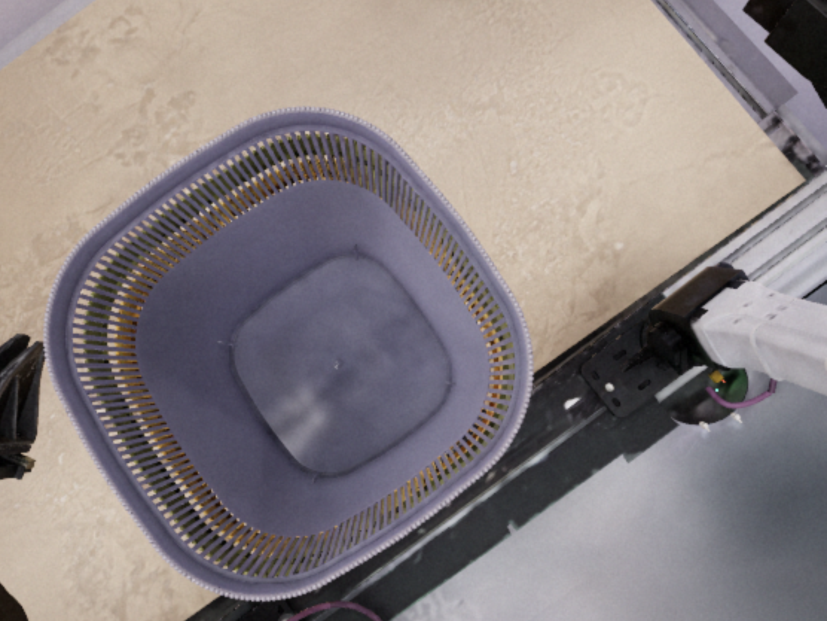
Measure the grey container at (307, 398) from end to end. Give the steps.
Real span ≈ 25.8 cm
Edge pixels: (105, 481), (466, 223)
Span in the image = sqrt((466 - 105)^2 + (481 - 223)^2) = 444 px
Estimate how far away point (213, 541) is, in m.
0.42
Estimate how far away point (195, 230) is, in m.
0.47
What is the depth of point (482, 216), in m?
0.75
